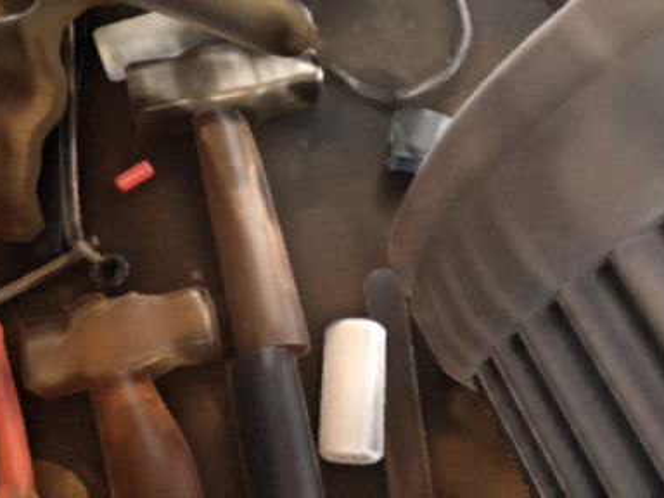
How far is it from the hammer at [158, 341] over to point [657, 95]?
Options: 20.1 cm | 30.1 cm | 67.4 cm | 45.0 cm
Answer: 20.1 cm
how far away is the red handled pliers at [9, 427] from the white cylinder at [357, 343]
Options: 18.8 cm | 13.3 cm
Answer: 13.3 cm
Estimate the distance that separates point [414, 440] and the small red cylinder at [123, 178].
Options: 57.2 cm | 9.2 cm | 16.9 cm | 31.1 cm
Answer: 16.9 cm
Find the distance between the hammer at [158, 341] and the camera.
Options: 28.7 cm | 9.6 cm | 49.7 cm | 16.6 cm
Answer: 28.7 cm
Which of the two, the red handled pliers at [9, 427] or the small red cylinder at [123, 178], is further from the camera?
Options: the small red cylinder | the red handled pliers
Answer: the small red cylinder
how far away is point [192, 329] from the camera in this shot
Options: 49.8 cm | 28.8 cm
Answer: 28.8 cm
